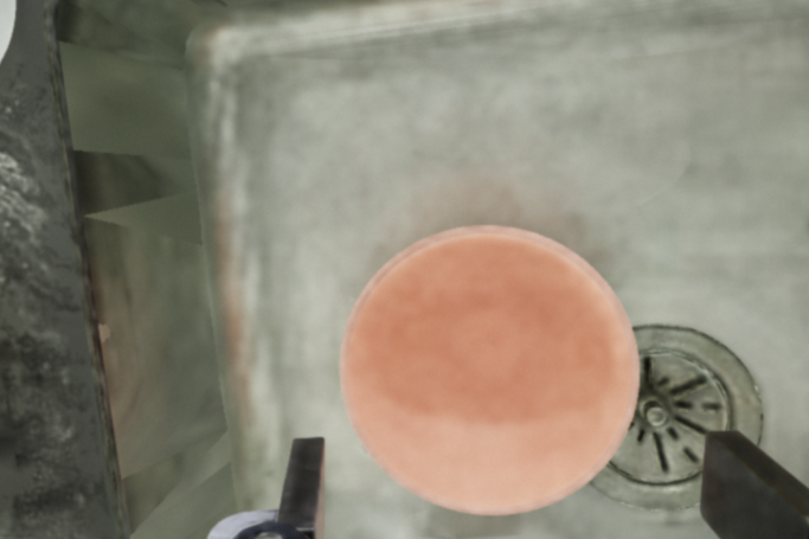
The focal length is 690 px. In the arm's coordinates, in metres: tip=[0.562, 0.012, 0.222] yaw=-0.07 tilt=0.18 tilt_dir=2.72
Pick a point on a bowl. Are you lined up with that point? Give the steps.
Bowl: at (458, 335)
Spot straight below the gripper: (494, 287)
Gap right in the picture ≈ -0.021 m
Gap up in the picture ≈ -0.031 m
Picture right, in the arm's axes = (cos(yaw), sin(yaw)) = (cos(-0.07), sin(-0.07)) = (0.998, -0.070)
Picture up, in the arm's axes = (-sin(yaw), cos(yaw)) = (0.070, 0.998)
Move = gap right × picture right + gap up × picture up = -0.021 × (0.998, -0.070) + (-0.031) × (0.070, 0.998) = (-0.023, -0.029) m
Target = tip + move = (0.562, 0.012) + (-0.023, -0.029) = (0.539, -0.017) m
Distance to move = √((-0.023)² + (-0.029)²) = 0.037 m
Lined up (within 0.02 m)? 0.037 ≥ 0.02, so no
